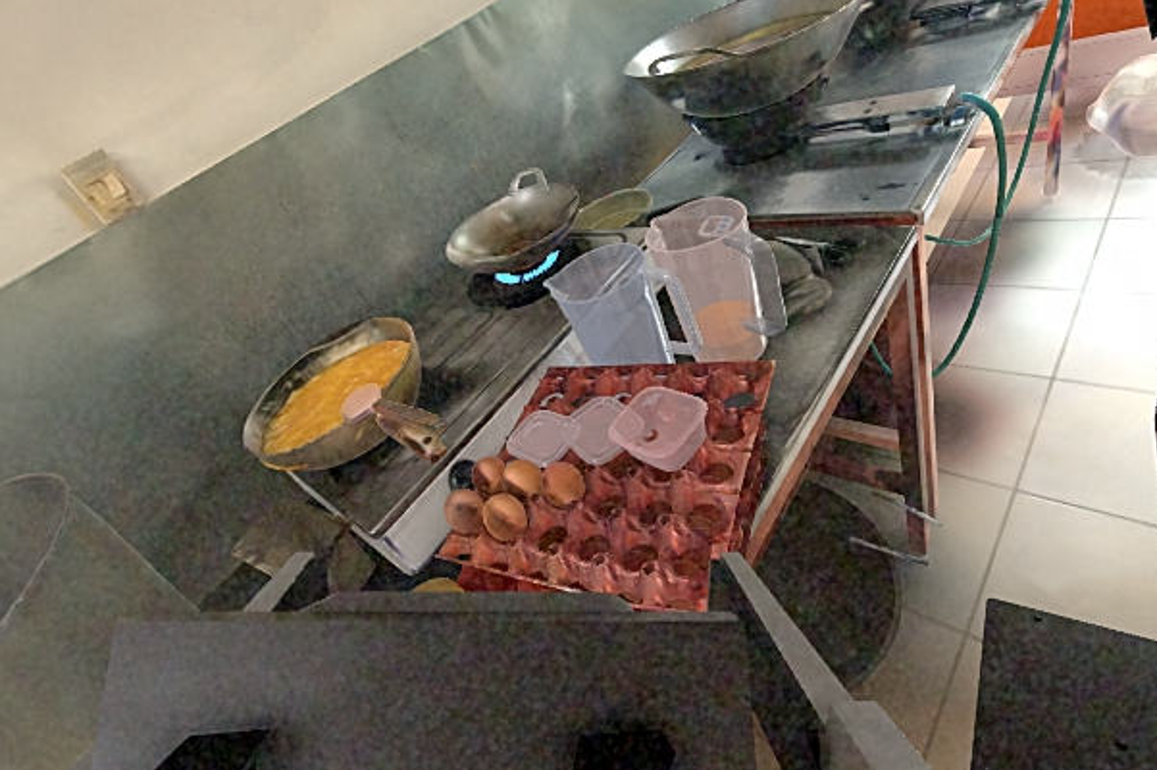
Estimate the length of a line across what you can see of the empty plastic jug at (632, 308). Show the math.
True size ≈ 15.6 cm
Endpoints: (579, 341), (679, 280)
Apparent size = sqrt((679 - 579)^2 + (341 - 280)^2) = 117 px
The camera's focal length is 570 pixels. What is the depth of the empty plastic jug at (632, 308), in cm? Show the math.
Distance = focal length * true size / apparent size = 570 * 15.6 / 117 = 76.0 cm
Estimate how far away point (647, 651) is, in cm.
2.4
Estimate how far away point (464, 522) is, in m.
0.58
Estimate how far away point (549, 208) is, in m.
1.12
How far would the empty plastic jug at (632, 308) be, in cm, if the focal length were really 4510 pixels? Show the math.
Distance = focal length * true size / apparent size = 4510 * 15.6 / 117 = 601.3 cm
